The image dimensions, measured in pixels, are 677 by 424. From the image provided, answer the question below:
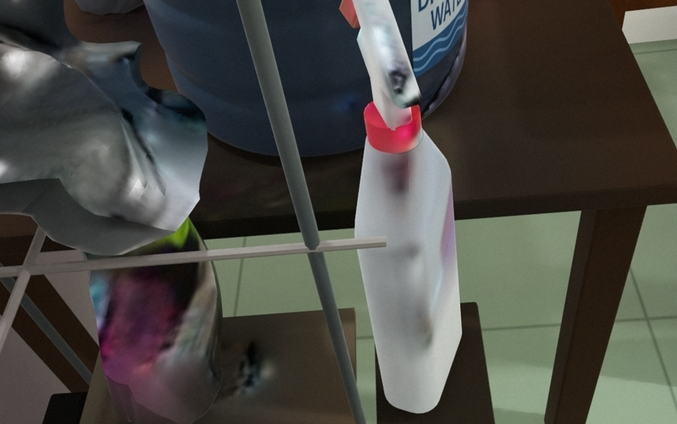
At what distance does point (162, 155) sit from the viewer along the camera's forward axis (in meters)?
0.401

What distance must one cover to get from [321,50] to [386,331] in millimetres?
205

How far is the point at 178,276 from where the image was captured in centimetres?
49.0

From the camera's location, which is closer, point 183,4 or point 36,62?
point 36,62

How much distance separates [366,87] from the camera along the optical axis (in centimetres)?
53.2

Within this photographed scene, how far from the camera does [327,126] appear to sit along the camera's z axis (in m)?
0.548

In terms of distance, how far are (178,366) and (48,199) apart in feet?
0.697

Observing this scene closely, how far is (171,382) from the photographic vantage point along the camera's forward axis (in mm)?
517

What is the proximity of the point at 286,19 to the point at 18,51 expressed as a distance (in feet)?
0.583

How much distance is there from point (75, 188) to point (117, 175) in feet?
0.077

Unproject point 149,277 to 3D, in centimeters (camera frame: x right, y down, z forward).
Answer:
(-12.9, 4.5, 47.3)

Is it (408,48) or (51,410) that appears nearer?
(408,48)

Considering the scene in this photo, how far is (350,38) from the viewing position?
1.614ft

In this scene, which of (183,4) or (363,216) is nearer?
(363,216)

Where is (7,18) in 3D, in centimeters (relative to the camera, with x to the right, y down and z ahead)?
(-19.8, -11.6, 41.2)

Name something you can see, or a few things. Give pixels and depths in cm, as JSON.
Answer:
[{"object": "white spray bottle", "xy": [406, 204], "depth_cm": 40.8}]

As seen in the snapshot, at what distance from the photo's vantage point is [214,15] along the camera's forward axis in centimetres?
48.9

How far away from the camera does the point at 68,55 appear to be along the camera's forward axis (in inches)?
16.81
